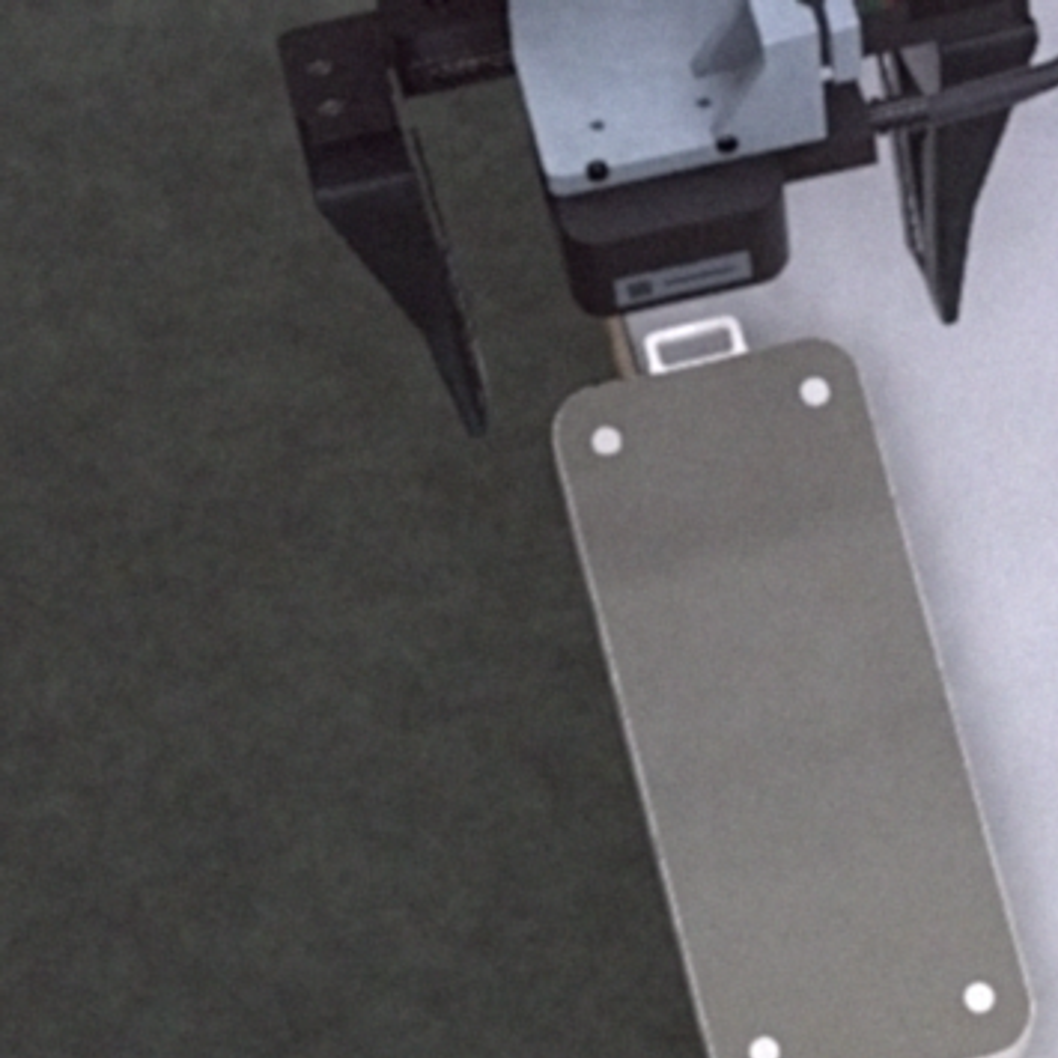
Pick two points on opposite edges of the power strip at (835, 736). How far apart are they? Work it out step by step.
Actual span ≈ 7.0 cm
Opposite edges: (638, 788), (953, 706)
Span in the image = √((953 - 638)² + (788 - 706)²) = 325 px
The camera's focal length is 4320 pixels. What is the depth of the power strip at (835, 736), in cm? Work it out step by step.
Depth = focal length × actual span / span in the image = 4320 × 7.0 / 325 = 93.0 cm
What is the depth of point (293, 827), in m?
1.60
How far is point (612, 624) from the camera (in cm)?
93.6
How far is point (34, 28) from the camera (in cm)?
167.4
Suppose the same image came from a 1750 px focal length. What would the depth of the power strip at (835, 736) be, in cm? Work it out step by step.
Depth = focal length × actual span / span in the image = 1750 × 7.0 / 325 = 37.7 cm
